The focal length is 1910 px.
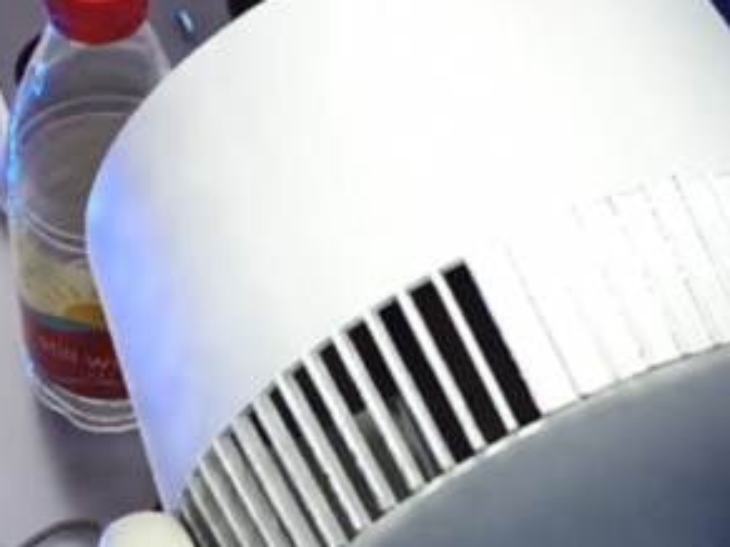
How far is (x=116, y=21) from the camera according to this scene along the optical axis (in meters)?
0.564

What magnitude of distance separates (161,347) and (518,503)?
100mm

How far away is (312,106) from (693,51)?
0.099 meters

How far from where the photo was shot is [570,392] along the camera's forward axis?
41.8 centimetres

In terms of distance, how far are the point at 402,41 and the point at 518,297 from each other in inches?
3.00

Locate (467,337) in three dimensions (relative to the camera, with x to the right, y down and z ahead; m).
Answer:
(0.023, 0.014, 0.425)

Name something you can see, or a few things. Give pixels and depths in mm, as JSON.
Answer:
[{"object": "white fan", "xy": [568, 417], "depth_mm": 419}]

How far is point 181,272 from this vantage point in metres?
0.477

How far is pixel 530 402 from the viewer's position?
48.7cm

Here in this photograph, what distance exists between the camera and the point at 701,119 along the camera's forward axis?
46.0 centimetres

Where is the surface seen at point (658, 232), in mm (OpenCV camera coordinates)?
(67, -9, 433)

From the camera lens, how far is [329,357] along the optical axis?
515mm

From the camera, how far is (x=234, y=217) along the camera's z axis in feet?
1.527

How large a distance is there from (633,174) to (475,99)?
0.042 m

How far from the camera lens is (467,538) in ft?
1.484
